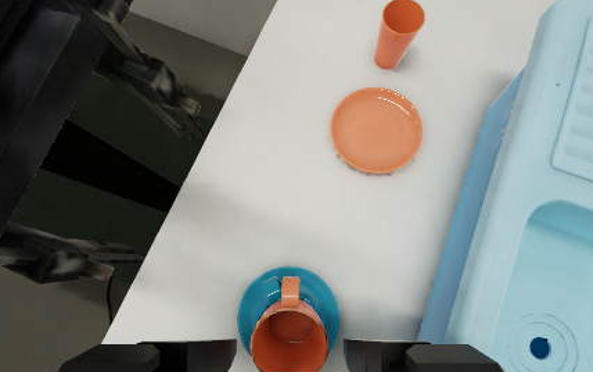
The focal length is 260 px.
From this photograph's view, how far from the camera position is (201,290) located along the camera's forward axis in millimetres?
252

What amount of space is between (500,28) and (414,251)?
288mm

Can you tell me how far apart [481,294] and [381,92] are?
8.90 inches

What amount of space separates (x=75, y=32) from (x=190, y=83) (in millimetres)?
979

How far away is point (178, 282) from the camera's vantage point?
25.5cm

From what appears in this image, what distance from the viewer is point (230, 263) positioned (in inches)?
10.21

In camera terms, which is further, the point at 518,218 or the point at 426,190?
the point at 426,190

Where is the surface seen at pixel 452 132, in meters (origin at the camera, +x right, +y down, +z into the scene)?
(0.175, -0.054, 0.293)

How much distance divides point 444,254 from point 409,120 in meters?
0.148

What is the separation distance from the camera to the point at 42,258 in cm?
19.6

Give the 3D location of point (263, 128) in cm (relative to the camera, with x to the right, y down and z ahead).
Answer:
(-3.5, -5.9, 30.3)

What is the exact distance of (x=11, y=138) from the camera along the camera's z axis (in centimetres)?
18.2

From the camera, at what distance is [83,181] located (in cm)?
38.5

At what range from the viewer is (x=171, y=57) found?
1.146 m

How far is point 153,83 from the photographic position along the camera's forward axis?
9.59 inches

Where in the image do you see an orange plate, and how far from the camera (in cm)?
(376, 129), 29.3 cm

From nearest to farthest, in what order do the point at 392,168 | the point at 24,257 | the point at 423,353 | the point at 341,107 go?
the point at 423,353
the point at 24,257
the point at 392,168
the point at 341,107

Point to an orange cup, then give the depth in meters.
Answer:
[290, 340], 0.212 meters

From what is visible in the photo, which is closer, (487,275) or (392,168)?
(487,275)
